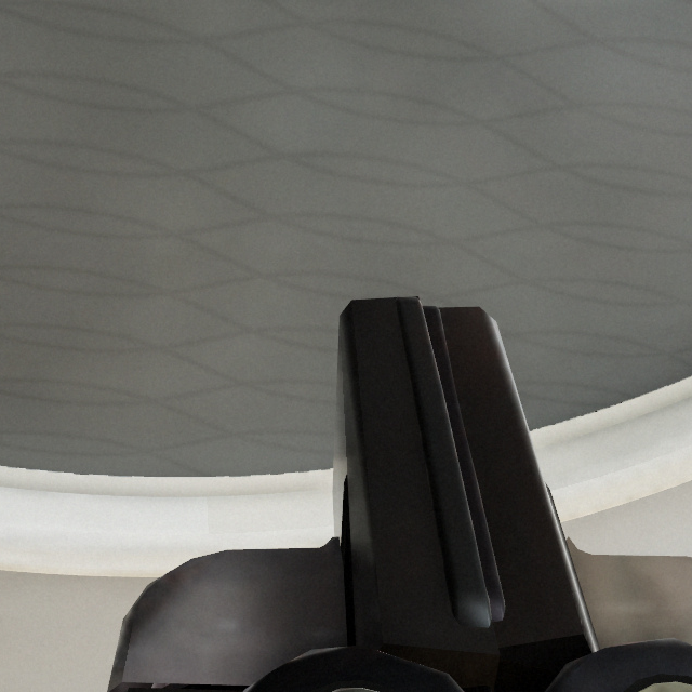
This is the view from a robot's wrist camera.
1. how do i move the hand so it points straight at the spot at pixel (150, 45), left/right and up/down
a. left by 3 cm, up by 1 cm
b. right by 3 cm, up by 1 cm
a
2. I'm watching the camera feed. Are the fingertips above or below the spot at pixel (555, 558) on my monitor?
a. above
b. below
a
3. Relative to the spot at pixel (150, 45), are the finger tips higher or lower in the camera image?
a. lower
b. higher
a
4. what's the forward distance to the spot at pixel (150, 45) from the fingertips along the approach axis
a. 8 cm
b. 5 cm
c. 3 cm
a
